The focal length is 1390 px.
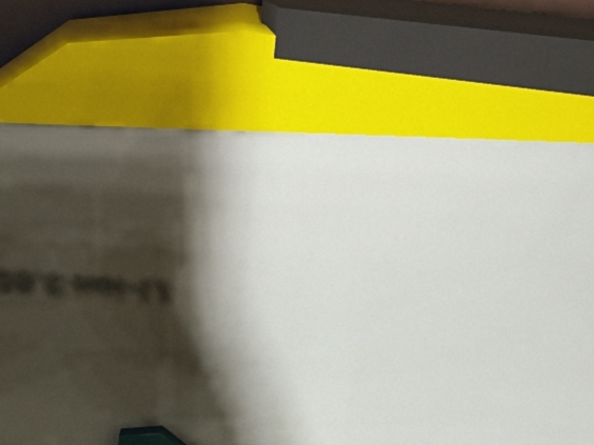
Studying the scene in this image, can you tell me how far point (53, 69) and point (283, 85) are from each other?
17mm

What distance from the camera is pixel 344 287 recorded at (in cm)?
10.8

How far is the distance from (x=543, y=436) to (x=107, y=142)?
0.04 m

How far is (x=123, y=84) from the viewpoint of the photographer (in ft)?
0.33

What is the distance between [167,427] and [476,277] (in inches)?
1.12

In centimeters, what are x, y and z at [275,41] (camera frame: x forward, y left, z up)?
(9.8, 0.2, 1.3)

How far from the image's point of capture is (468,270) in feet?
0.35

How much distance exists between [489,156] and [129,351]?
0.107 ft

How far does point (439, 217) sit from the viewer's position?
0.343 feet

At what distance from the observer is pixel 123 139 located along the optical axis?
0.10 metres

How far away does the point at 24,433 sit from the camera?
0.378 feet

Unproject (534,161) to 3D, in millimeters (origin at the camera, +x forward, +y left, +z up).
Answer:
(102, -18, 5)

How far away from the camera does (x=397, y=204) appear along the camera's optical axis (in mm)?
104

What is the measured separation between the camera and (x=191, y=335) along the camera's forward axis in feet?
0.36

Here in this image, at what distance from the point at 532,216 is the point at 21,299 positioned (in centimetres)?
4.0

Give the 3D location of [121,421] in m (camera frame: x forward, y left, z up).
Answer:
(0.114, 0.014, -0.016)

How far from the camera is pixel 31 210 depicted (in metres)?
0.11
